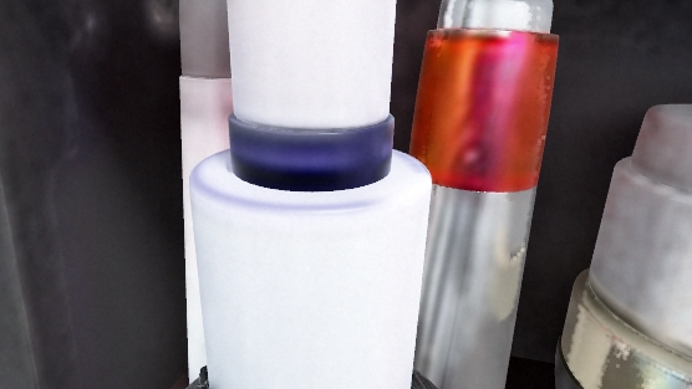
estimated depth of pixel [406, 341] (mm): 71
depth difference (pixel [533, 223] farther than pixel [627, 283]) (mm): 58
distance camera to pixel [621, 152] (mm): 158
farther from lens, pixel [565, 342] or pixel [529, 24]: pixel [565, 342]
3D distance between pixel [627, 283] and pixel [621, 152] (mm): 62
